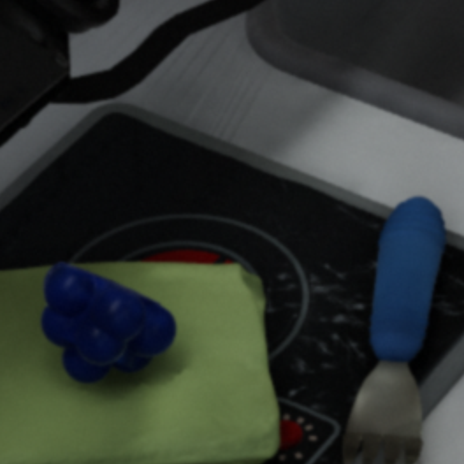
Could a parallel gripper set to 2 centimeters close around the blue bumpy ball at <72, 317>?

no

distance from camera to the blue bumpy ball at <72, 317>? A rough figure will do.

101 centimeters

